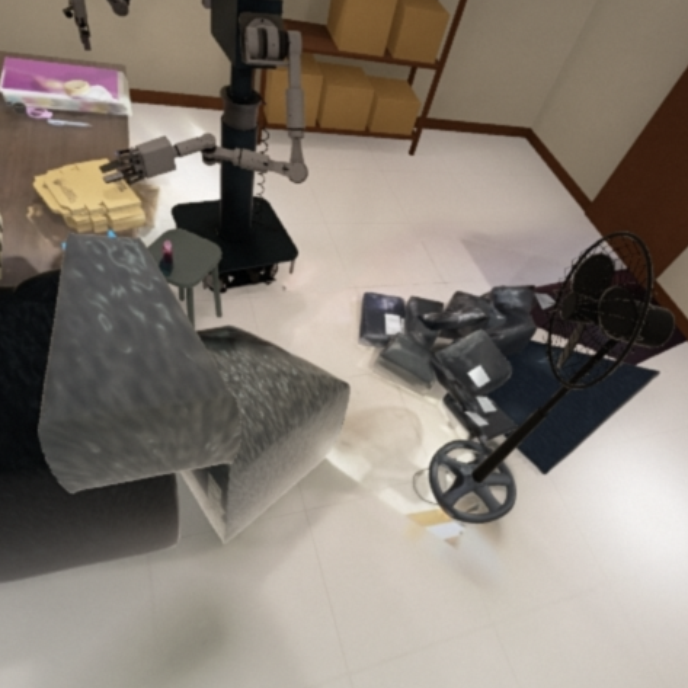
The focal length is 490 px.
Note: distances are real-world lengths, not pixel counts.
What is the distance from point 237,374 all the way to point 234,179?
111.6 cm

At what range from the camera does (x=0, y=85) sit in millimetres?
1937

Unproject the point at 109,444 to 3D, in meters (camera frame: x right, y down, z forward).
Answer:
(-0.446, 0.193, 0.933)

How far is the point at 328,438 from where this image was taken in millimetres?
1843

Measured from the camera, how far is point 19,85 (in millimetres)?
1965

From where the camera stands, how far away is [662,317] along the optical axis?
4.401 ft

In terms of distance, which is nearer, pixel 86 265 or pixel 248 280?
pixel 86 265

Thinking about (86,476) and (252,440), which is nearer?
(86,476)

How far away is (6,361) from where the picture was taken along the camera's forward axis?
1161 millimetres

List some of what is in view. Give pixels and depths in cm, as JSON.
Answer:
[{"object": "dark parcel", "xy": [402, 358], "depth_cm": 240.6}]

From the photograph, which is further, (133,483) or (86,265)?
(133,483)

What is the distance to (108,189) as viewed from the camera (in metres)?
1.642

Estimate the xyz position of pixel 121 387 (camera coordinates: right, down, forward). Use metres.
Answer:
(-0.408, 0.082, 0.908)

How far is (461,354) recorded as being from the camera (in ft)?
7.633

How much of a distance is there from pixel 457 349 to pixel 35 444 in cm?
175.8

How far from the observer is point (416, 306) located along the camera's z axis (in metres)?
2.648

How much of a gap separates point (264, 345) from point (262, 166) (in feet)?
1.890

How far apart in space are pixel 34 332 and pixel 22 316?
58 millimetres
